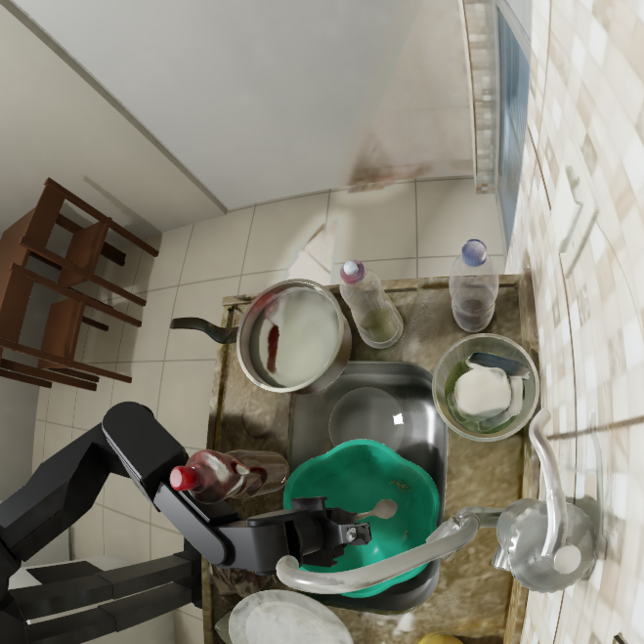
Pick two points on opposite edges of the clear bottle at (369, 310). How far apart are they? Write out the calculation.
Actual span: about 5.9 cm
Endpoints: (353, 318), (390, 300)
Apparent span = sqrt((390 - 353)^2 + (318 - 300)^2) = 41 px
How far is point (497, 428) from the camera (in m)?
0.49
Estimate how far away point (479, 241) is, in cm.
38.3
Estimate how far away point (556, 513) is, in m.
0.20
